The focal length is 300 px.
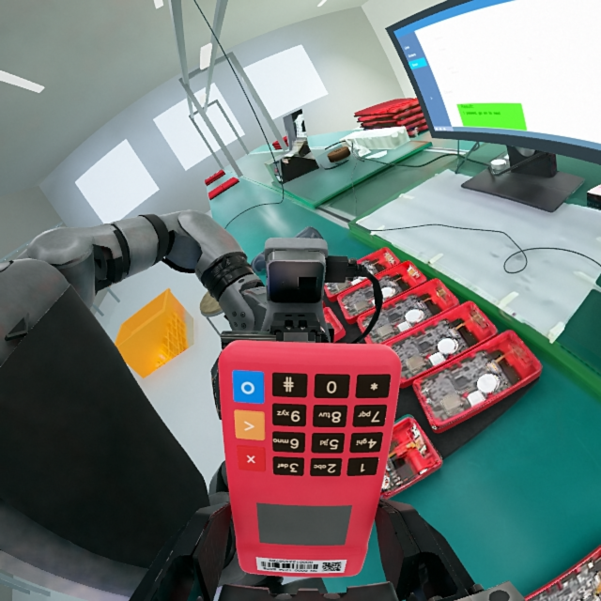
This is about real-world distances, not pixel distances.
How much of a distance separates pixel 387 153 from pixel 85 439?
1075 millimetres

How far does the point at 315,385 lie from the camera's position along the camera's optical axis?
0.093m

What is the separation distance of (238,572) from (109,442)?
0.237 meters

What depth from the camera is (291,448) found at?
0.314 ft

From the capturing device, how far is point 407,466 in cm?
22.8

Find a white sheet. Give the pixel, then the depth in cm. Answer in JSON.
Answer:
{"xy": [542, 291], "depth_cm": 26.3}

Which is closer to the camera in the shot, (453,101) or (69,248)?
(69,248)

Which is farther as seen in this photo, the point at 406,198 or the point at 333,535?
the point at 406,198

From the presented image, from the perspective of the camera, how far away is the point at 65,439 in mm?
102

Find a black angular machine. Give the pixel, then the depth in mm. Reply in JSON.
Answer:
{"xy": [288, 161], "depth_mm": 1147}

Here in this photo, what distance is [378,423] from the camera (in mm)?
94

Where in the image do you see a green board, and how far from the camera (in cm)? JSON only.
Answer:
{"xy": [330, 188], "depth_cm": 87.8}

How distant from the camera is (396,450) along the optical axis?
0.245 metres

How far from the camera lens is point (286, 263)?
20.5cm

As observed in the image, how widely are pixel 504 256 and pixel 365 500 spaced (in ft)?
1.200

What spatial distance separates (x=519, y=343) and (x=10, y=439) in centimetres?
39.3

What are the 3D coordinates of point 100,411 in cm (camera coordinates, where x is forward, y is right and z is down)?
(13.8, -11.7, 6.5)

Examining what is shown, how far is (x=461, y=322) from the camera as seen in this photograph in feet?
1.038

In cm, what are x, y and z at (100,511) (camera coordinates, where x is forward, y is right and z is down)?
(10.0, -10.3, 10.8)

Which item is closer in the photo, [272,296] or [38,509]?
[38,509]
